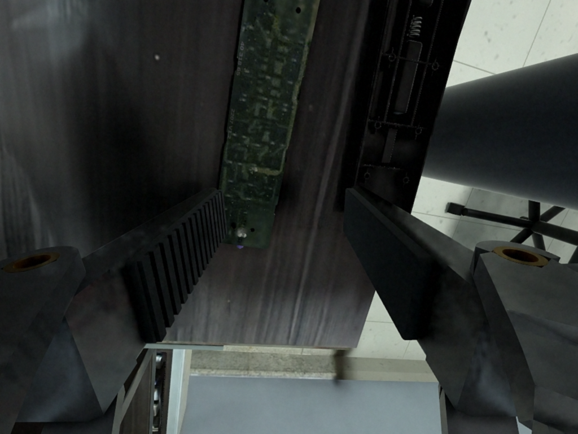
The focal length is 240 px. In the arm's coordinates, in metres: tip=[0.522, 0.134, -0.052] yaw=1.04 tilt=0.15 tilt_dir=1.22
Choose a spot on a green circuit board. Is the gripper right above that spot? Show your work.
Green circuit board: at (276, 100)
Going straight down, the gripper lands at: (275, 190)
Offset right in the image: about 0.002 m
Offset up in the image: about 0.051 m
Image right, in the arm's axes = (cos(yaw), sin(yaw)) = (cos(1.04), sin(1.04)) = (0.506, 0.862)
Image up, in the arm's axes = (-sin(yaw), cos(yaw)) = (-0.862, 0.506)
Move = offset right * image right + offset up * image up = 0.002 * (0.506, 0.862) + 0.051 * (-0.862, 0.506) = (-0.043, 0.028) m
Goal = tip + move = (0.522, 0.134) + (-0.043, 0.028) = (0.479, 0.162) m
Length of the move = sqrt((-0.043)^2 + 0.028^2) = 0.051 m
Lined up (within 0.02 m)? 0.051 >= 0.02, so no
